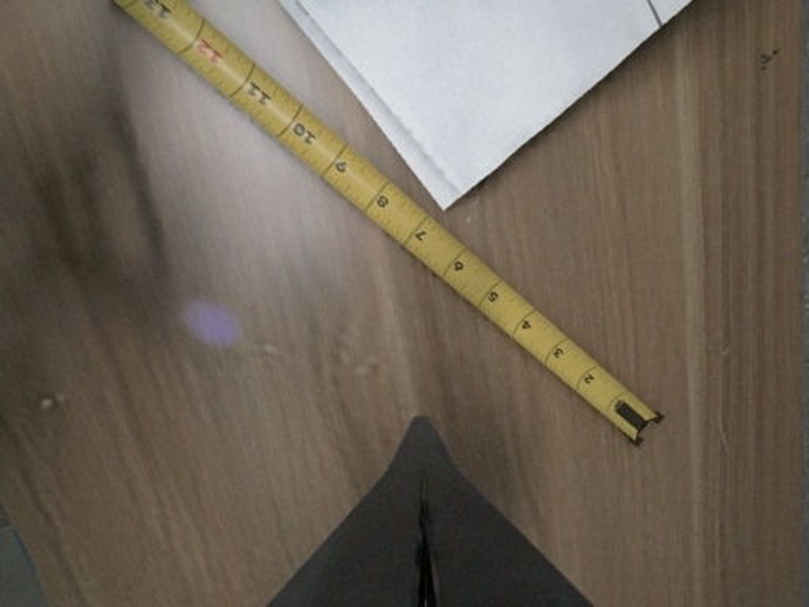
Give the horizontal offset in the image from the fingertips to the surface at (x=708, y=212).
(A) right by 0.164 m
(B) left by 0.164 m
(A) right by 0.164 m

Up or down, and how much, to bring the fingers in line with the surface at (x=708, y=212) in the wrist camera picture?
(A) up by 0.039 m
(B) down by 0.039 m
(A) up by 0.039 m

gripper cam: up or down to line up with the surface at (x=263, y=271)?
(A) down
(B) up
(B) up

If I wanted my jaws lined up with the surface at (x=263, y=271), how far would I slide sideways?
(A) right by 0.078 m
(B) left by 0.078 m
(B) left by 0.078 m

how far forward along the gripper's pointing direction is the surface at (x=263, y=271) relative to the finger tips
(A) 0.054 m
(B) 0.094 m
(B) 0.094 m

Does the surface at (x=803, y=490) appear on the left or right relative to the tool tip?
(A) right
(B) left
(A) right

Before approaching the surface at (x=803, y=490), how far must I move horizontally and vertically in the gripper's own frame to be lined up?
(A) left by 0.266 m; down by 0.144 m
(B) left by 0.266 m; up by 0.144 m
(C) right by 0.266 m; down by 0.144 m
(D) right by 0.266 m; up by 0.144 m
(C) right by 0.266 m; down by 0.144 m

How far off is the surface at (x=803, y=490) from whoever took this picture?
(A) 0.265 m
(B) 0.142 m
(A) 0.265 m

